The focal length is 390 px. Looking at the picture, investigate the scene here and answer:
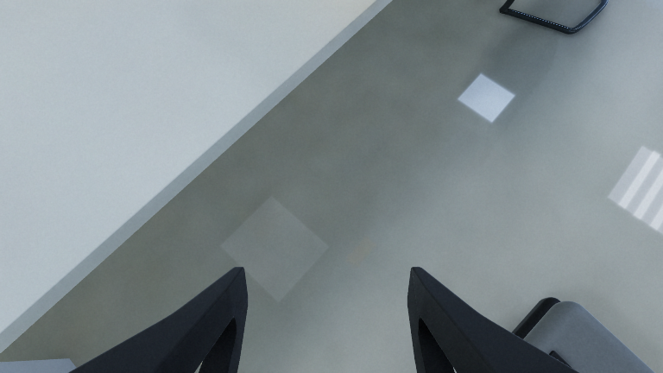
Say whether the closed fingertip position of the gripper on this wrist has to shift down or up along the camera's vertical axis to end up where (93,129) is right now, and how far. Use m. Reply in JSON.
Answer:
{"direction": "up", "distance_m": 0.087}

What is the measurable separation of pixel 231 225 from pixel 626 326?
43.53 inches

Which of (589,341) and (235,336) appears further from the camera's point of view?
(589,341)

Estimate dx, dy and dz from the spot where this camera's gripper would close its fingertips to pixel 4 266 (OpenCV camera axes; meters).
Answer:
(-0.283, 0.040, 0.221)

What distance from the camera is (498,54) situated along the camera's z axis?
136.8 cm

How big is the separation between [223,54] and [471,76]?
1.113 metres

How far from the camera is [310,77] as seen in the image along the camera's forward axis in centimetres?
133.7

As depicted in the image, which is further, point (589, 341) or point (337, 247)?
point (337, 247)

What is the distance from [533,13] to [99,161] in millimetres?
1561

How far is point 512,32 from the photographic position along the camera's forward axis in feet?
4.610

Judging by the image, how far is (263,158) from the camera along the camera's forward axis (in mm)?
1222

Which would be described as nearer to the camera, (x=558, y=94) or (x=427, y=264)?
(x=427, y=264)

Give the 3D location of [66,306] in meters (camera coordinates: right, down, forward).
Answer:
(-0.718, 0.325, 1.059)

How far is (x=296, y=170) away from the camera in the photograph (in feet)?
3.956

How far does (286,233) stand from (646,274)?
101.0 cm

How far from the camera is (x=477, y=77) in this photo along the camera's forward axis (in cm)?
133.3

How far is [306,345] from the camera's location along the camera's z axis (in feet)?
3.339

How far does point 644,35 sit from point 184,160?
1701 mm

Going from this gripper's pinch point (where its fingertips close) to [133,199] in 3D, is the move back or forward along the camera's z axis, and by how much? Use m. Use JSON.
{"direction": "forward", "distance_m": 0.244}

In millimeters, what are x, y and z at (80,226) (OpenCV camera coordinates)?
(-226, 36, 352)

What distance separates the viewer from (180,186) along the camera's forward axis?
0.386 metres

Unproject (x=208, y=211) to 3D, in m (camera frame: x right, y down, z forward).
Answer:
(-0.365, 0.073, 1.158)

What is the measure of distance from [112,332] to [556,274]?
1213 millimetres

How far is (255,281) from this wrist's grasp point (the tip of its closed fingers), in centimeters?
101.3

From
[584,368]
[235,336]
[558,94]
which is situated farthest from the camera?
[558,94]

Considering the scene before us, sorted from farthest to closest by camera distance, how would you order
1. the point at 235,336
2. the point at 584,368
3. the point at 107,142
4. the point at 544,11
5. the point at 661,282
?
1. the point at 544,11
2. the point at 661,282
3. the point at 584,368
4. the point at 107,142
5. the point at 235,336

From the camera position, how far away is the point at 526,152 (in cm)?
122.4
